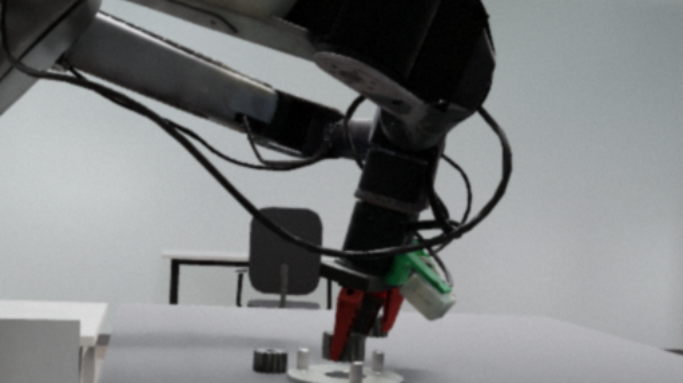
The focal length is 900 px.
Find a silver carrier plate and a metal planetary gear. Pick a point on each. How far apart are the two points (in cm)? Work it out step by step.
Silver carrier plate: pixel (369, 380), depth ≈ 103.5 cm
Metal planetary gear: pixel (356, 350), depth ≈ 87.7 cm
Offset across the image ≈ 6.6 cm
Depth offset = 103.5 − 87.7 = 15.8 cm
Straight-line distance = √(offset across the image² + depth offset²) = √(6.6² + 15.8²) = 17.1 cm
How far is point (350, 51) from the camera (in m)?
0.56
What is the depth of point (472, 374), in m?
1.16
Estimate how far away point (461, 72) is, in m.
0.60
